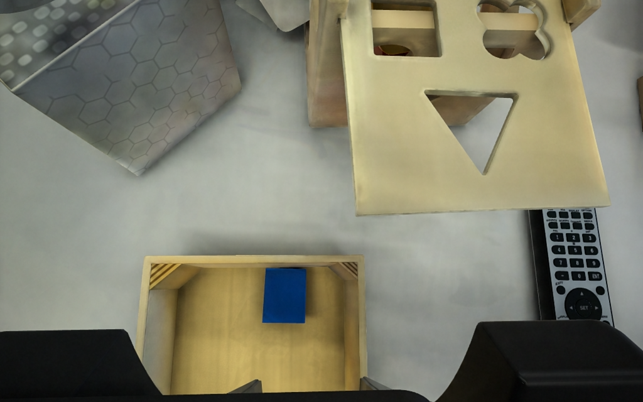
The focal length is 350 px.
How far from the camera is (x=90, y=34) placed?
16.0 cm

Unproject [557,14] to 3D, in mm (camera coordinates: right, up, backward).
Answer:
(127, 101, -191)

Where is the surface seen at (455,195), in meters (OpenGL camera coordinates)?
(0.061, 0.002, -0.161)

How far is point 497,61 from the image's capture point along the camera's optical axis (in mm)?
180

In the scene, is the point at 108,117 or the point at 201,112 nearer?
the point at 108,117

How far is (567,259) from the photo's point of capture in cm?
27.5

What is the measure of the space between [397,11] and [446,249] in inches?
7.25

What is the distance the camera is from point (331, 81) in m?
0.232

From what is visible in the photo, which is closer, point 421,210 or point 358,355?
point 421,210

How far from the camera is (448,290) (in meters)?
0.283

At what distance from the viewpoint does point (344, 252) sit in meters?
0.281

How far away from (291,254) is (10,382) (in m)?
0.238

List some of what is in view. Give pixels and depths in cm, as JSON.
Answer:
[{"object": "wooden shape sorter cube", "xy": [394, 117], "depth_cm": 16.7}, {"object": "blue block", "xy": [289, 282], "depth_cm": 25.4}]

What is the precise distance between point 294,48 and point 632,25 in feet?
1.127

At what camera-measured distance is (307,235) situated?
281mm

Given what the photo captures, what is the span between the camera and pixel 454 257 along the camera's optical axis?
0.948 feet

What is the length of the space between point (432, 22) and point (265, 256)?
16.0cm

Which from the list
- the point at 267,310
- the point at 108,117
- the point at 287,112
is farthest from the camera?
the point at 287,112
